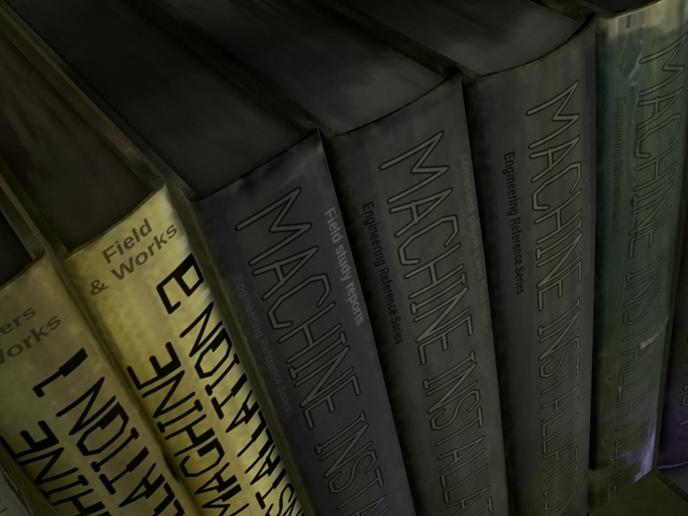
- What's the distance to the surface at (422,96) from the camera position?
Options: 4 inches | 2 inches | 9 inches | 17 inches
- 9 inches
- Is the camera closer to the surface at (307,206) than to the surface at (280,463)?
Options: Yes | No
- Yes
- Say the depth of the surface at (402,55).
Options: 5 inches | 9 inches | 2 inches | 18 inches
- 9 inches
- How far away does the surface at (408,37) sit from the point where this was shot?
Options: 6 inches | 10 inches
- 10 inches
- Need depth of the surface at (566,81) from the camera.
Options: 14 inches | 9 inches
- 9 inches
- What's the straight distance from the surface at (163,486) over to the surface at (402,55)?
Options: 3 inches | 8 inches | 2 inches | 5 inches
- 5 inches
